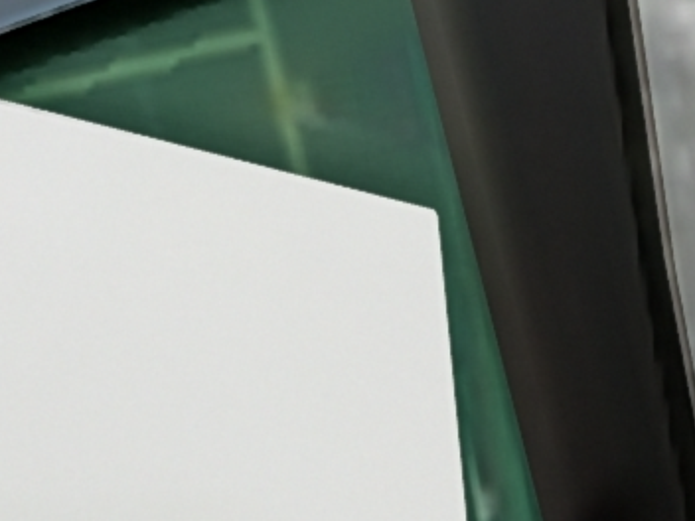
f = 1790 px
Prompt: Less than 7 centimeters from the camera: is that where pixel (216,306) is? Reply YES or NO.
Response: NO

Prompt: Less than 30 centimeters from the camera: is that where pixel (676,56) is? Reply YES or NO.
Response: YES

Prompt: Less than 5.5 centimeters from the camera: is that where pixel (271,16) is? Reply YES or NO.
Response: NO

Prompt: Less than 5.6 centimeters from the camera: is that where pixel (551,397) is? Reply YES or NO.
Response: NO

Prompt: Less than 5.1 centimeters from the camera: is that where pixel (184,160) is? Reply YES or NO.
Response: NO

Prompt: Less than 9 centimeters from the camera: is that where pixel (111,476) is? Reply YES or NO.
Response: NO

